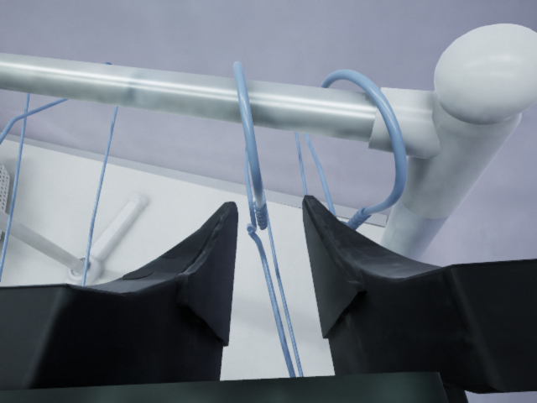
[request] Side of the spot at pixel (340, 45) with respect to the end effector: left or right?
[reply] The answer is right.
[request] Side of the spot at pixel (239, 133) with respect to the end effector: left or right?
[reply] The answer is left.
[request] Side of the spot at pixel (220, 51) with respect to the end effector: left or right?
[reply] The answer is left.
[request] how far in front of the tool tip is the spot at pixel (220, 51), along the approach
Report lengths in millimeters.
[reply] The spot at pixel (220, 51): 325 millimetres.
[request] Estimate how far from the lens the spot at pixel (340, 45) is. Report lengths in millimeters.
[reply] It's 368 millimetres away.
